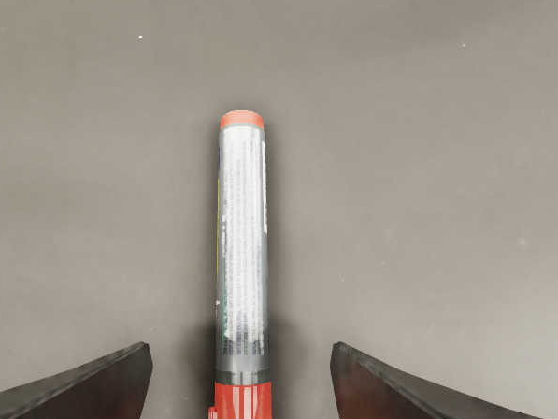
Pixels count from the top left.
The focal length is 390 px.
Q1. Estimate how far from the lens pixel (422, 173) is. Use centimetres.
A1. 15.9cm

Q2. Are the camera and pixel (40, 349) separated by more than 10cm?
A2. yes

Q3. Please report the distance between the lens and pixel (248, 176). Use centimetres.
A3. 13.3cm

Q4. what is distance of pixel (21, 96) to the camera
Use centimetres.
A4. 15.3cm

Q5. Can you tell if pixel (23, 235) is closer to the camera than pixel (436, 111)?
A5. yes

